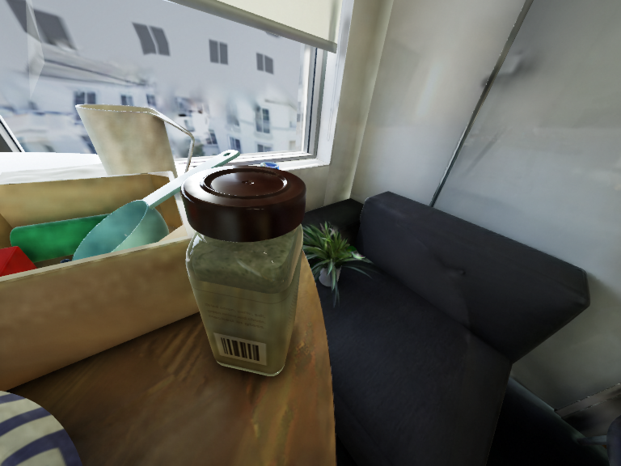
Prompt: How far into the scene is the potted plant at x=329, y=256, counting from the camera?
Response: about 97.5 centimetres

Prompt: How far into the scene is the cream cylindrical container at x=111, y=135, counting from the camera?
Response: about 22.6 centimetres

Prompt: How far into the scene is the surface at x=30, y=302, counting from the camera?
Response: about 8.6 centimetres

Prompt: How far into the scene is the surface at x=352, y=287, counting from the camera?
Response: about 104.9 centimetres

